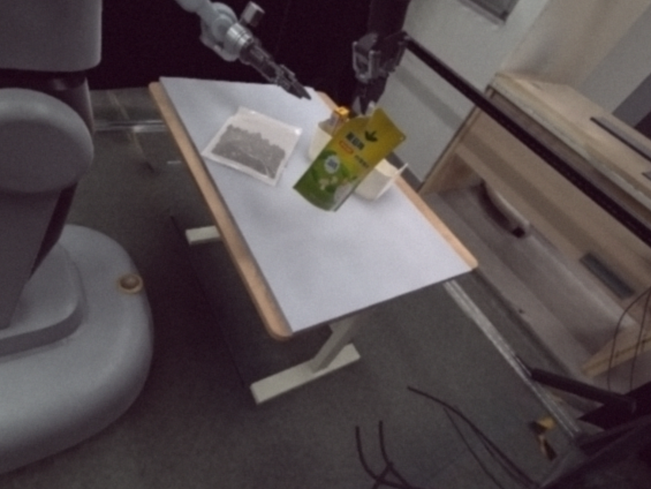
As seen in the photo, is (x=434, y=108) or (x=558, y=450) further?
(x=434, y=108)

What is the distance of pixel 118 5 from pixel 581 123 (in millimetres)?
2135

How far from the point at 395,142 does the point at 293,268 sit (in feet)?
1.023

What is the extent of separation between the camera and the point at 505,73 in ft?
5.861

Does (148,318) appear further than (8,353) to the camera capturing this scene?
Yes

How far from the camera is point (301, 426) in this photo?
1126mm

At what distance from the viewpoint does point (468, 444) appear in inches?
50.95

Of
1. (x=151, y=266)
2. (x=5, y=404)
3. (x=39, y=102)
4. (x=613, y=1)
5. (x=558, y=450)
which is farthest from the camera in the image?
(x=613, y=1)

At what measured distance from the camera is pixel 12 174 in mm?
455

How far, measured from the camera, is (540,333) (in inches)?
71.59

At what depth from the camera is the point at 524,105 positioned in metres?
1.707

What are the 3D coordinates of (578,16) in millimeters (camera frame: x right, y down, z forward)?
(1134, -1029, 1753)

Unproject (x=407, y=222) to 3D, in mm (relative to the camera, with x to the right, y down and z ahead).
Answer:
(197, -56, 944)

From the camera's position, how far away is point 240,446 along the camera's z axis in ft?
3.369

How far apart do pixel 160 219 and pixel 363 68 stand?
113.3 centimetres

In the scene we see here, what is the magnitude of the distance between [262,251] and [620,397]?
4.596 feet

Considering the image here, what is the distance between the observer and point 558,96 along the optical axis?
6.363 feet
